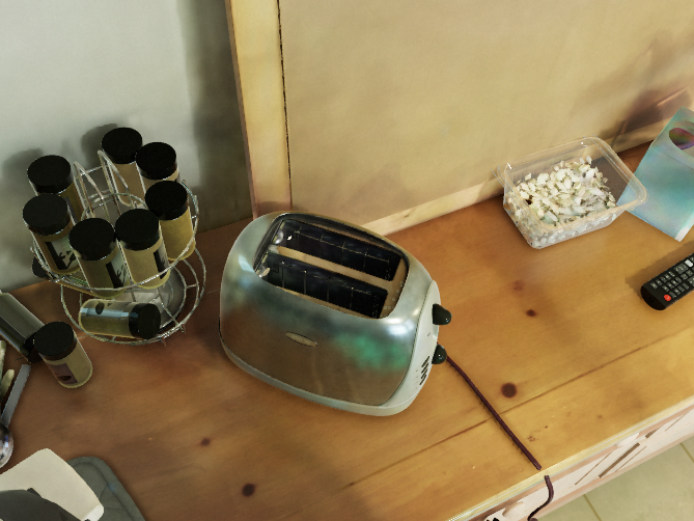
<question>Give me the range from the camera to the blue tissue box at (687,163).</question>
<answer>approx. 0.932 meters</answer>
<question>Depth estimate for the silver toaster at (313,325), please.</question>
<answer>approx. 0.711 meters</answer>
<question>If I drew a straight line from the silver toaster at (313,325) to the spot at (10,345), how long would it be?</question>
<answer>approx. 0.419 meters</answer>
